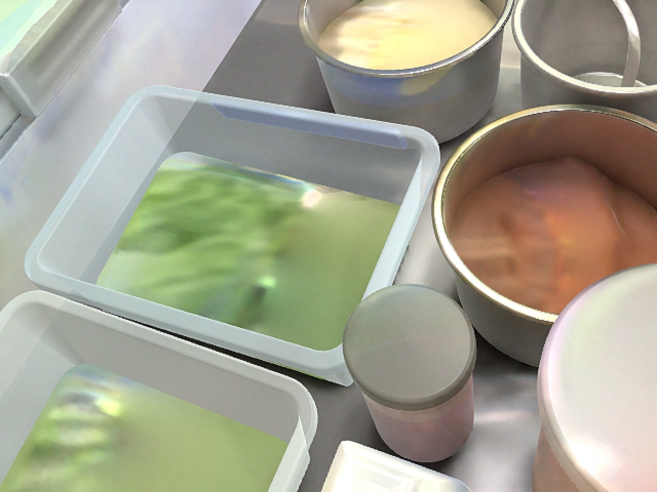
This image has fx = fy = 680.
How far does the surface at (518, 204) lie from the point of view of this shot (cm)? Roughly is fine. Spell it out.

Forty-four centimetres

What's the depth to the surface at (493, 301) (cm)? Roughly is fine. Spell it out.

Thirty-six centimetres

Depth reading at the small cylindrical container @ (403, 364) (cm)? Roughly is fine. Spell it out.

Thirty-three centimetres

distance from camera to the long spoon @ (631, 77) (cm)? Roughly is fine. Spell it out.

Forty-eight centimetres

Camera distance of the surface at (419, 122) (cm)? Roughly is fine. Spell it out.

Fifty-one centimetres

